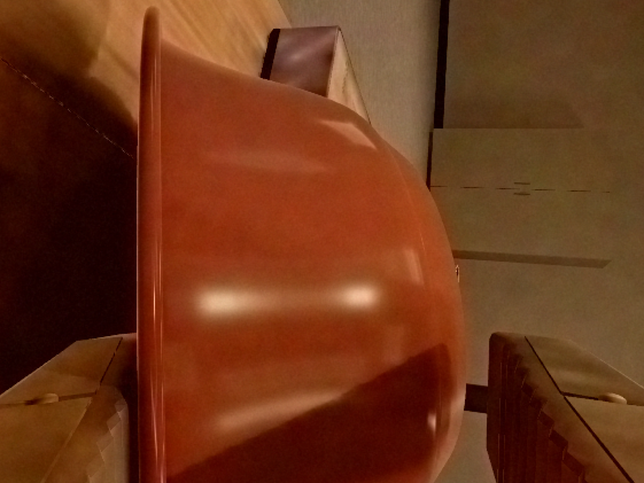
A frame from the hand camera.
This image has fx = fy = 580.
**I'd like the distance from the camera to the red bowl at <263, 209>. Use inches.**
4.1

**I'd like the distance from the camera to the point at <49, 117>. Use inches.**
6.6

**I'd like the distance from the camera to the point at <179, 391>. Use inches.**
3.5

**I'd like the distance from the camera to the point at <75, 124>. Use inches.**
7.0

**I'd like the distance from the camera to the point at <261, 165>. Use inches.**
4.2

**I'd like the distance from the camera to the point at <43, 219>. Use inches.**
6.7

